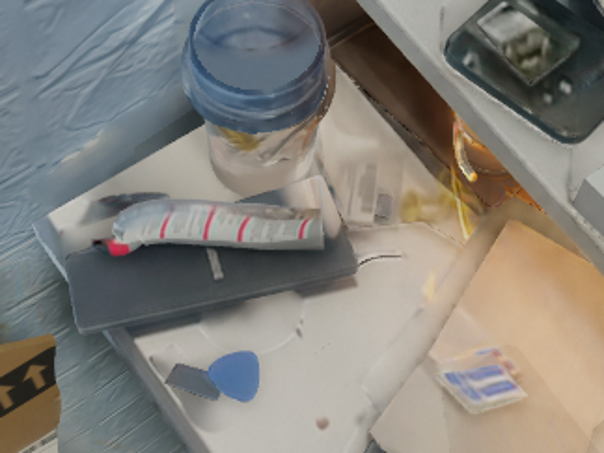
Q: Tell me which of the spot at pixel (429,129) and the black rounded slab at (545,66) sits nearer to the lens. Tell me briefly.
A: Pretty sure it's the black rounded slab at (545,66).
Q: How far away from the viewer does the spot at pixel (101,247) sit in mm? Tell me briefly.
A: The spot at pixel (101,247) sits about 650 mm away.
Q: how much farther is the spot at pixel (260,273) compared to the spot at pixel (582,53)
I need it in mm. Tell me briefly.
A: Around 97 mm, I think.
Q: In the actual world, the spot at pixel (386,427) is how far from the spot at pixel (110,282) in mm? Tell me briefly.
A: approx 171 mm
